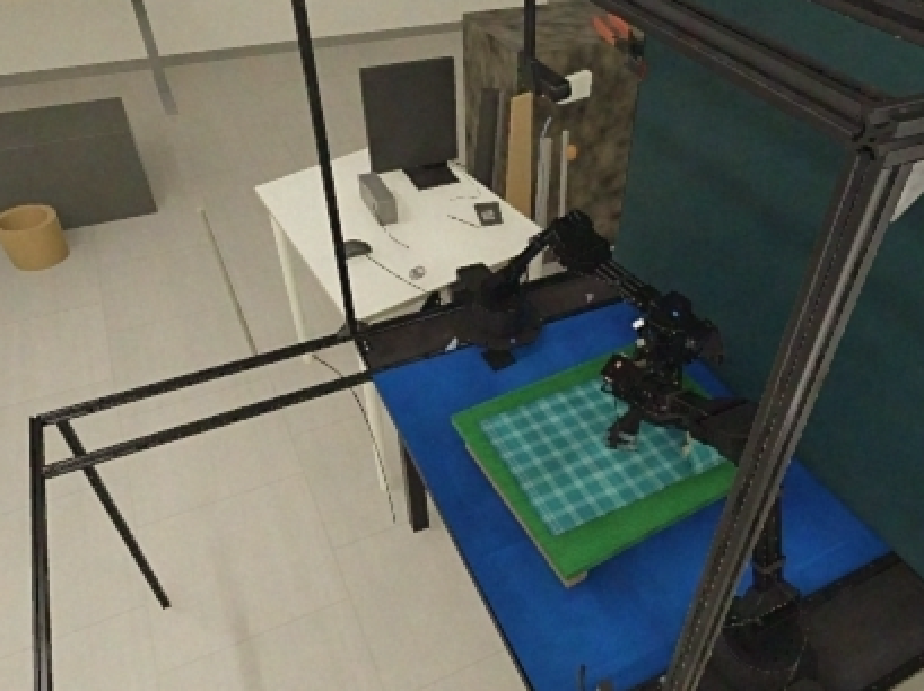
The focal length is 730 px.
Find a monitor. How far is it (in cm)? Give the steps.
Pixel: (425, 123)
Opposite edges: (405, 61), (421, 189)
Size in pixels = sqrt((421 - 405)**2 + (189 - 61)**2) = 129 px
Real size ~ 38.1 cm
Depth = focal length * real size / size in pixels = 730 * 38.1 / 129 = 215.6 cm
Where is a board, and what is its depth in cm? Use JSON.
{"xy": [570, 547], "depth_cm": 123.4}
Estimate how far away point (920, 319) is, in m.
1.18
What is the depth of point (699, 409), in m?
1.05
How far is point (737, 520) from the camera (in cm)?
47.2
